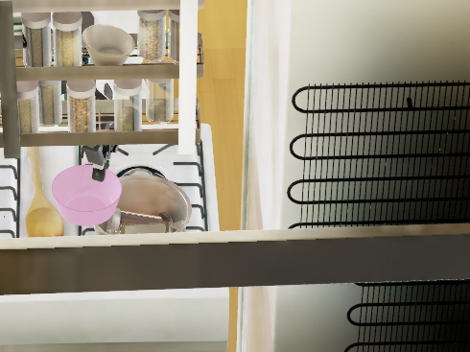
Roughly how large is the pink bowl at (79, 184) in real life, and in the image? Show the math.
Physical size: about 11.3 cm
Opposite edges: (52, 195), (119, 195)
Size in pixels = 119 - 52 = 67 px
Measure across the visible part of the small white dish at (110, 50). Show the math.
Physical size: about 7.9 cm
Opposite edges: (84, 45), (135, 45)
Size in pixels = 135 - 84 = 51 px
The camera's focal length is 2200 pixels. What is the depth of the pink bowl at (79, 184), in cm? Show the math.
Depth = focal length * physical size / size in pixels = 2200 * 11.3 / 67 = 371.0 cm
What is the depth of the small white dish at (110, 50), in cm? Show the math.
Depth = focal length * physical size / size in pixels = 2200 * 7.9 / 51 = 340.8 cm
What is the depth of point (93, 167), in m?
3.722
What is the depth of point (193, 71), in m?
3.238
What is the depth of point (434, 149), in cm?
342.8
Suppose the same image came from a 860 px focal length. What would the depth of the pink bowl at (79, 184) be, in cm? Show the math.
Depth = focal length * physical size / size in pixels = 860 * 11.3 / 67 = 145.0 cm
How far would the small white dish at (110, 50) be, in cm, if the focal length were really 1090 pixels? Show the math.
Depth = focal length * physical size / size in pixels = 1090 * 7.9 / 51 = 168.8 cm
